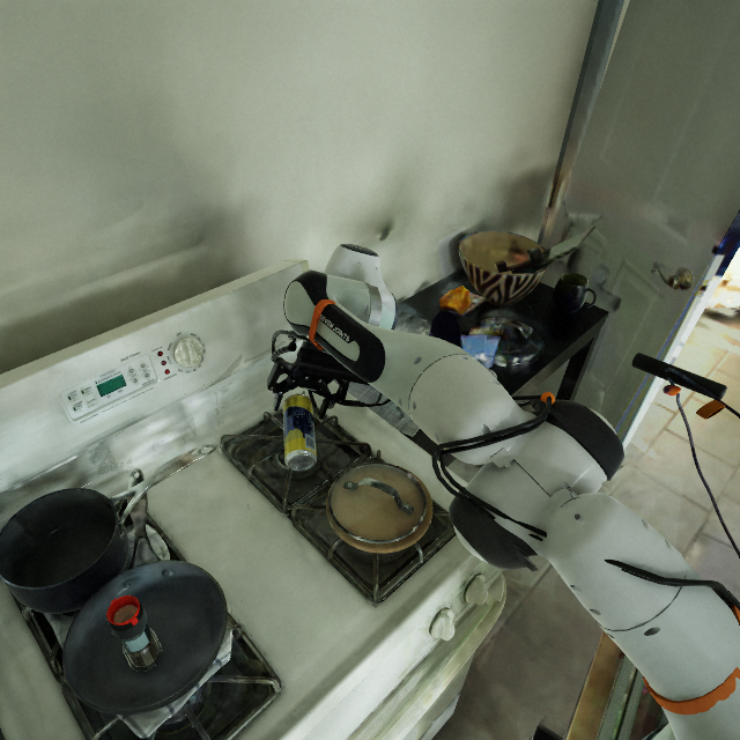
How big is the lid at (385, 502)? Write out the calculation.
Physical size ~ 16.5 cm
Endpoints: (328, 502), (426, 502)
Apparent size = 426 - 328 = 98 px
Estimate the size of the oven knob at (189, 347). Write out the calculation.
Physical size ~ 5.3 cm
Endpoints: (189, 336), (189, 367)
Apparent size = 367 - 336 = 31 px
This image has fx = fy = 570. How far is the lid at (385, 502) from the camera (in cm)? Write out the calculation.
Distance = focal length * physical size / apparent size = 570 * 16.5 / 98 = 96.0 cm
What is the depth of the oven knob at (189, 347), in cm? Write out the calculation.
Distance = focal length * physical size / apparent size = 570 * 5.3 / 31 = 97.5 cm
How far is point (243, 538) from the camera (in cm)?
95.8
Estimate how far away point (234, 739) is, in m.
0.74
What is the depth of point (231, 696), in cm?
79.1
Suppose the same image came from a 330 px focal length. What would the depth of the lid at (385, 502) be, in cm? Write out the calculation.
Distance = focal length * physical size / apparent size = 330 * 16.5 / 98 = 55.6 cm
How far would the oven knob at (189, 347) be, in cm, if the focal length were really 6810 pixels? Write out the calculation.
Distance = focal length * physical size / apparent size = 6810 * 5.3 / 31 = 1164.3 cm
